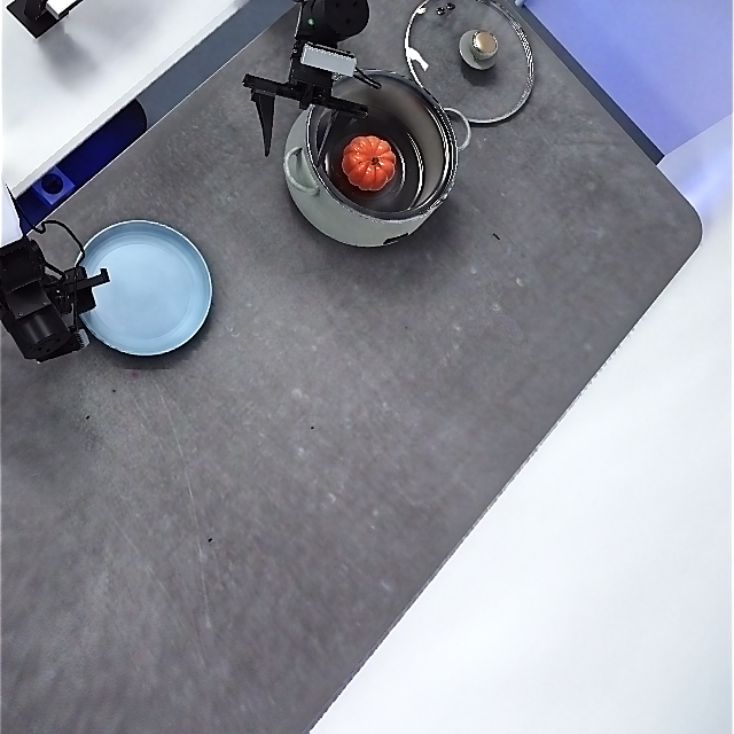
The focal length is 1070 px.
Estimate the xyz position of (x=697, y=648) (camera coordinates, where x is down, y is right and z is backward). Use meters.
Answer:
(0.240, 0.283, -0.915)

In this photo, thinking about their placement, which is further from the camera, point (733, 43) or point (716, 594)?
point (733, 43)

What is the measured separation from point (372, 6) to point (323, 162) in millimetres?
322

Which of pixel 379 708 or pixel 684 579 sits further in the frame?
pixel 379 708

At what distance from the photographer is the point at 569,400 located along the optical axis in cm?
174.3

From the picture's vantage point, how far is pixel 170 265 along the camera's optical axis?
1.560 metres

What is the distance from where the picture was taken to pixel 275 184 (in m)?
1.645

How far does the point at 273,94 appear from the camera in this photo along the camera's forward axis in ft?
4.481

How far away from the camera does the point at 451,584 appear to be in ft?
5.015

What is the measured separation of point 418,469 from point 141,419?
1.385 feet

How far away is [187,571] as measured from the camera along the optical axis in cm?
148.8

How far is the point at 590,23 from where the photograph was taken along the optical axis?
106.03 inches

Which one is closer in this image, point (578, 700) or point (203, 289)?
point (578, 700)

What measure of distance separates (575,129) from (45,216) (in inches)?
40.86

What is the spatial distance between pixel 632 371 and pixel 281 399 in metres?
0.538

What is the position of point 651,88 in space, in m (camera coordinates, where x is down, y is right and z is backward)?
(-0.704, 0.721, -2.713)

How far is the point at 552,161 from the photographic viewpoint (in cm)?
182.2
